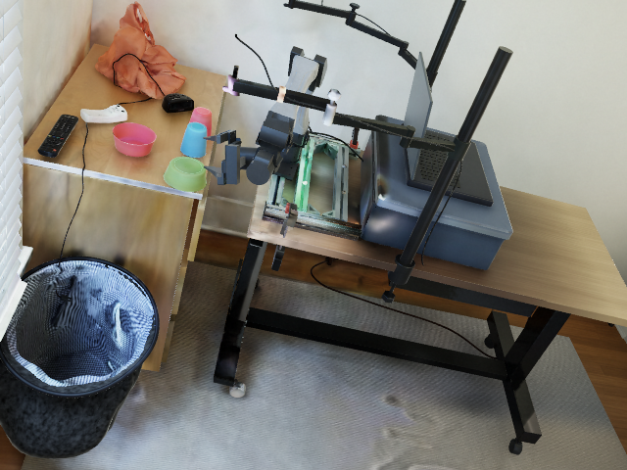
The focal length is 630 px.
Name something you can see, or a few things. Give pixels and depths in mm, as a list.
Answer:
- green bowl (193, 169): 1731 mm
- red bowl (140, 145): 1753 mm
- white remote (112, 116): 1874 mm
- orange towel (139, 45): 2066 mm
- blue cup (197, 131): 1825 mm
- black remote (55, 143): 1687 mm

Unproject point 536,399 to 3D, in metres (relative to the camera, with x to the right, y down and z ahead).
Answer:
(0.904, 0.670, 2.573)

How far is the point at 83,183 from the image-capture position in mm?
1703

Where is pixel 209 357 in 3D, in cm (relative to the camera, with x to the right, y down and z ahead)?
(-37.5, 44.2, 227.9)

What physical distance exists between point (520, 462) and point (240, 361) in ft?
3.537

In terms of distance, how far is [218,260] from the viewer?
2.712 metres

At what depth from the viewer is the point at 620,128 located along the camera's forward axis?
2607 mm

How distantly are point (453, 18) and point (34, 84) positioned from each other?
1.229m

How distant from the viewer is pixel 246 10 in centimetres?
228.9

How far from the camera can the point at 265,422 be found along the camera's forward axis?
213.0cm

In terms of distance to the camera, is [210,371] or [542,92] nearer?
[210,371]

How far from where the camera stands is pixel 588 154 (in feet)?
8.785

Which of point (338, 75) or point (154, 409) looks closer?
point (154, 409)

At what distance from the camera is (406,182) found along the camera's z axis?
1792mm

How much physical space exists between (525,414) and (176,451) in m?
1.228

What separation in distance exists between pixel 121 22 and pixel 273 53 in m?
0.569

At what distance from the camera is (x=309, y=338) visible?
2347 mm

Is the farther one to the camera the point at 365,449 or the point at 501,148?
the point at 501,148
